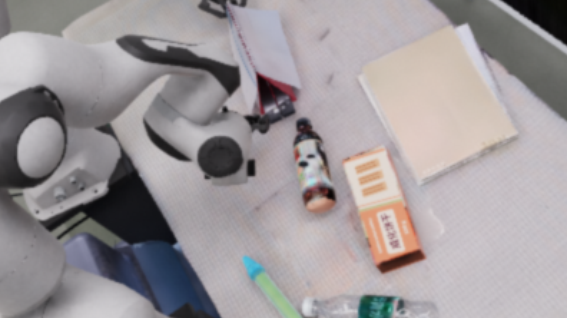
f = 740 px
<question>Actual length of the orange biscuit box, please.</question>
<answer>0.8 feet</answer>
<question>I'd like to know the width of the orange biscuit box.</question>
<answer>0.3 feet</answer>
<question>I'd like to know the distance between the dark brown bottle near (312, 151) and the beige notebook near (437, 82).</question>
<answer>0.9 feet</answer>
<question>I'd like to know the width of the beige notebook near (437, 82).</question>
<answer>0.7 feet</answer>
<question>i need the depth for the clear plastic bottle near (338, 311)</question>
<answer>4.1 feet</answer>
